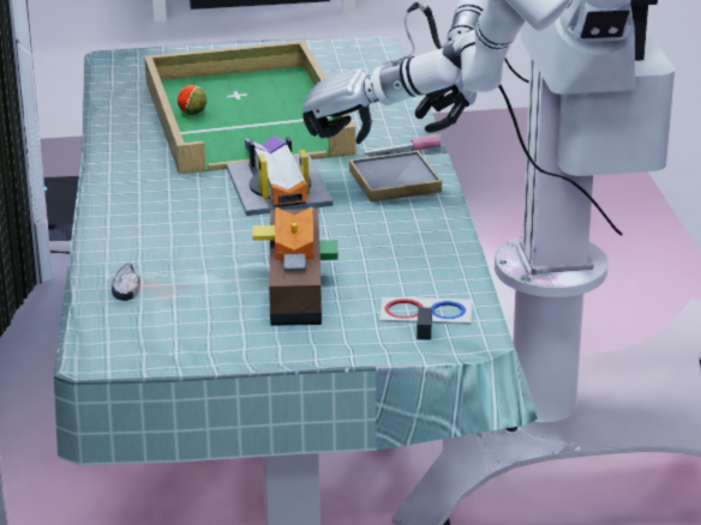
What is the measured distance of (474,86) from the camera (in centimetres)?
250.2

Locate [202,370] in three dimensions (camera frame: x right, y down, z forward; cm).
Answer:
(-19.9, 14.6, 233.3)

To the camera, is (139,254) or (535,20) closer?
(535,20)

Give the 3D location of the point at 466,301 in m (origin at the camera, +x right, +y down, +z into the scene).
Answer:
(0.165, 0.056, 2.481)

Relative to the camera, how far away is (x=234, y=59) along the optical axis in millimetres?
3216

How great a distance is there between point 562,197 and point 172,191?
0.650 meters

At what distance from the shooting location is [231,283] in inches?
100.03

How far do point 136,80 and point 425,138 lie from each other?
0.606 metres

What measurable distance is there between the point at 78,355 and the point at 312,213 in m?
0.434

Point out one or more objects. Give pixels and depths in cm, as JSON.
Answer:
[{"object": "white rectangular plate", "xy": [426, 318], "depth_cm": 239.8}]

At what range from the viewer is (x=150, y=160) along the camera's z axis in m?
2.910

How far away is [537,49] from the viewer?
2.811m

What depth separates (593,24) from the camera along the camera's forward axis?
2626 millimetres

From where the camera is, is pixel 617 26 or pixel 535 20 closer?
pixel 535 20

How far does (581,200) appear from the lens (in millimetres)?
2915

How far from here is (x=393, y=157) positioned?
287.5 cm

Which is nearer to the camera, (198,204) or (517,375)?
(517,375)

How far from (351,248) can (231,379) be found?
390 millimetres
